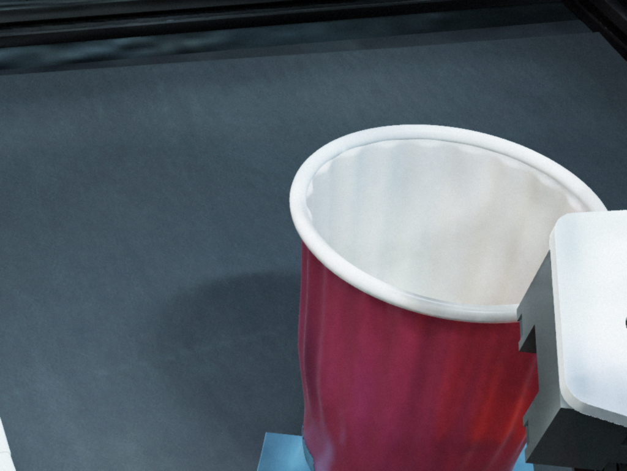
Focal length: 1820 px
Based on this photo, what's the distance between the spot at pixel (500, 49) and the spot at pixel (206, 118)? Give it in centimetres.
16.9
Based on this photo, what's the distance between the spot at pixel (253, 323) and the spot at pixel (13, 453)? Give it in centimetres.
11.5
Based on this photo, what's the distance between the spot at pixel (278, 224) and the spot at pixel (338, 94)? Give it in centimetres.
11.2
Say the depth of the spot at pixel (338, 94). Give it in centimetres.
82.6
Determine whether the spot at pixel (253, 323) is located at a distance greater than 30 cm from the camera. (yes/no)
yes
